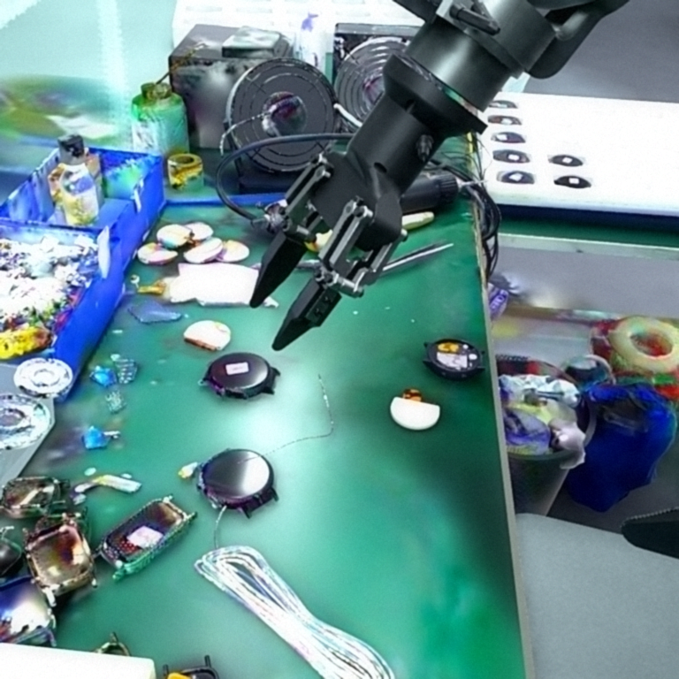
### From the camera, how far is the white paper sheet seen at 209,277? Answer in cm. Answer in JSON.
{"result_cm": 67.4}

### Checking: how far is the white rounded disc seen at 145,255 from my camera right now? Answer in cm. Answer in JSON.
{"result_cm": 69.3}

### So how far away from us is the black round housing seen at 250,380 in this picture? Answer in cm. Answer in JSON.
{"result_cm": 55.9}

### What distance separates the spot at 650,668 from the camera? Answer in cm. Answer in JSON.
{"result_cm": 93.2}

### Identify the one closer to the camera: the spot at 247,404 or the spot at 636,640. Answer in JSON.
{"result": "spot at 247,404"}

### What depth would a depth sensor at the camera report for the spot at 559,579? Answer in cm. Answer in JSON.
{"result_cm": 102.5}

